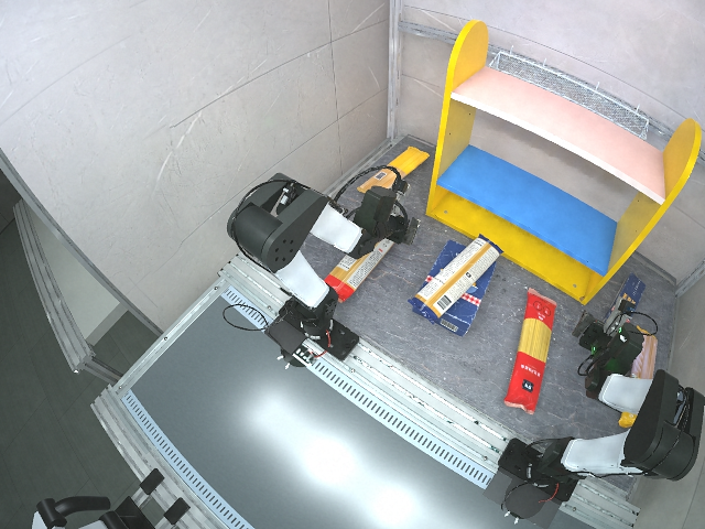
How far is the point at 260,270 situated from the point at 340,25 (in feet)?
2.255

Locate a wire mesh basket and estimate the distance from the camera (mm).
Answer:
(642, 132), 636 mm

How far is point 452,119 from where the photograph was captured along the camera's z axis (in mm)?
749

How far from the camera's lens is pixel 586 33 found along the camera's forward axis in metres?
0.598

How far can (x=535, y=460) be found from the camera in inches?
22.99

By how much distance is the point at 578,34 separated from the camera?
24.18 inches

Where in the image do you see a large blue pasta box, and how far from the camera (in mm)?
(463,309), 743 mm

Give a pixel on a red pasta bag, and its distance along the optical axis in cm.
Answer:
[524,373], 69.0 cm

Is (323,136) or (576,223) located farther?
(323,136)

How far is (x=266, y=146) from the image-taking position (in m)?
0.818

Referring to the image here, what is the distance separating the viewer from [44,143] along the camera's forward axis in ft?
1.247

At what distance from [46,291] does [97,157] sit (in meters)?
0.805

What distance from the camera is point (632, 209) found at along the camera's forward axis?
67.9 centimetres

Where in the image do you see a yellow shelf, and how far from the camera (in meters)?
(490, 202), 0.828 meters

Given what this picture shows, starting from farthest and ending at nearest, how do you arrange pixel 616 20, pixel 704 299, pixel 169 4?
pixel 704 299
pixel 616 20
pixel 169 4

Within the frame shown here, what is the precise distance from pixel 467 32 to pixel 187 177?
658mm

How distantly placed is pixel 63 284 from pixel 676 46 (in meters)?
1.892

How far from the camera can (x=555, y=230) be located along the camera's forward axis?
771 millimetres

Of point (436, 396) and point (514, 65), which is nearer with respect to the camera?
point (436, 396)

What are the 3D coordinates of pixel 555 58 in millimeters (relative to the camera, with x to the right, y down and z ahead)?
(535, -540, 705)

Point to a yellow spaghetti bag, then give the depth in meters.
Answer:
[401,163], 1.098 meters

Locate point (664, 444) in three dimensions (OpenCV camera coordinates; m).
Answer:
(0.361, 0.208, 0.252)
